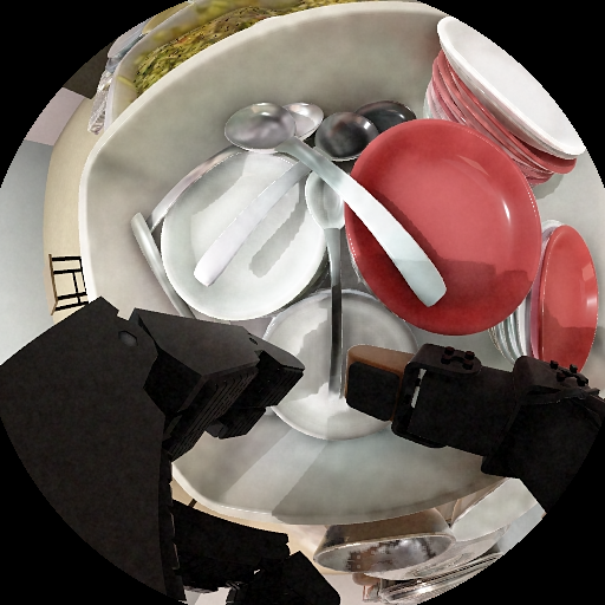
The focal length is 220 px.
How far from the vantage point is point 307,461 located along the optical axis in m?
0.113

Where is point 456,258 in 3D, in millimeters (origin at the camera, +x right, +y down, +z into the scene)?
(70, -20, 83)

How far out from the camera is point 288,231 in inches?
4.60

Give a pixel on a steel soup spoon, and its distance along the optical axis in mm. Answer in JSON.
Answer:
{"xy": [251, 218], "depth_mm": 94}

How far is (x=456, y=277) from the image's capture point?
0.276 ft

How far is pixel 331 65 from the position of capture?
71 millimetres

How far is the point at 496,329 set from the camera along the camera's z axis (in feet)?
0.308

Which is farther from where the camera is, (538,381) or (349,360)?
(349,360)

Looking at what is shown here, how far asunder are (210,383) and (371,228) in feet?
0.223

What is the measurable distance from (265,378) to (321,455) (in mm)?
79

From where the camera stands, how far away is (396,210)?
0.288ft

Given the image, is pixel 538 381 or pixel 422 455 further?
pixel 422 455

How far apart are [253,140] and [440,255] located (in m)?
0.112

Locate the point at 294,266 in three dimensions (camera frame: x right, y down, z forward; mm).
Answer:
(-4, -19, 114)

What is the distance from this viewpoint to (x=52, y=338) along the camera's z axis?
0.046 feet

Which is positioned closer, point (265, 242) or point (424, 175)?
point (424, 175)

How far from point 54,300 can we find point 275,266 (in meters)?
1.619

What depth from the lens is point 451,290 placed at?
0.279ft
